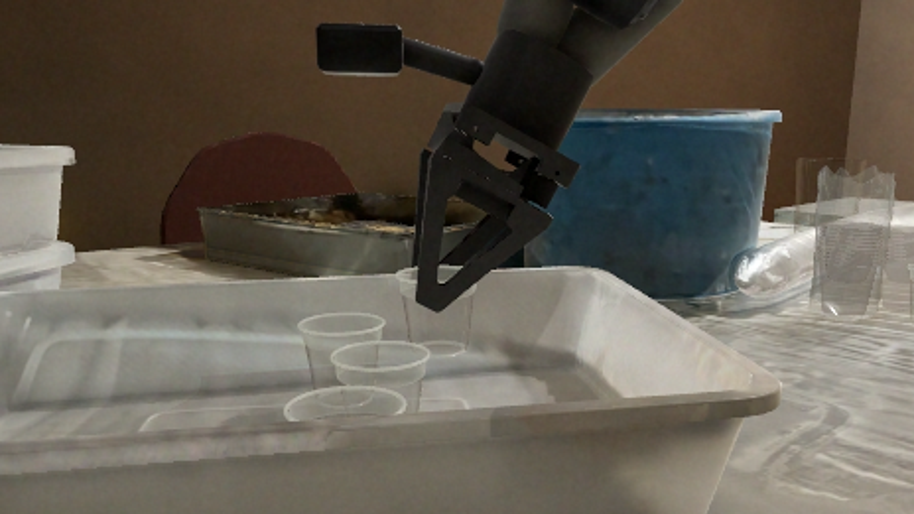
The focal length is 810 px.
how long is the stacked clear cups seen at 859,237 actually, not in the image
(in centimeters) A rough figure will do. Format: JSON
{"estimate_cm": 12}
Where along the depth axis is the stacked clear cups seen at 859,237, counting from the camera (centimeters)? A rough figure will do. Format: JSON
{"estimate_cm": 62}
